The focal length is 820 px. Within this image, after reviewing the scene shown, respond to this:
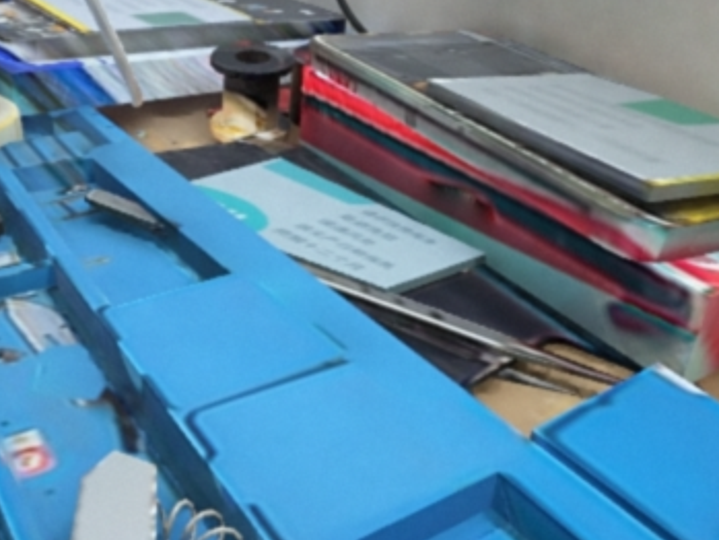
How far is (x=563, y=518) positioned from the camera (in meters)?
0.141

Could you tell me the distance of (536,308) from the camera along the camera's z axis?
0.216 m

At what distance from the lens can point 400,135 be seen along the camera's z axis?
257 millimetres

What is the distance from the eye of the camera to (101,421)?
166 millimetres

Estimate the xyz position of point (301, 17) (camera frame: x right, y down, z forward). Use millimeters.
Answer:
(-28, -119, 387)

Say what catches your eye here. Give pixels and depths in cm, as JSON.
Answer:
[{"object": "pale rectangular packet", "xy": [322, 233], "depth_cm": 23.5}]

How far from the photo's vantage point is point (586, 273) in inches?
8.09

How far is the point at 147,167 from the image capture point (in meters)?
0.260

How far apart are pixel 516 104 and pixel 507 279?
0.162 ft

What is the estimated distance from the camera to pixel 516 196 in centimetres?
22.0

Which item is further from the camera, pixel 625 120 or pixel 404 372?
pixel 625 120

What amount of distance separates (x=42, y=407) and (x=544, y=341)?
4.64 inches

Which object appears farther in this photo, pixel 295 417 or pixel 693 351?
pixel 693 351

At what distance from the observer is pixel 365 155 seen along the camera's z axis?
27.5cm

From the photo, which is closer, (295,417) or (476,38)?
(295,417)

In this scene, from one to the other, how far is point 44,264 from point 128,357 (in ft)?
0.177

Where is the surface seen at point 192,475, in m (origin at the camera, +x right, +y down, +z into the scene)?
(-0.032, 0.039, 0.154)
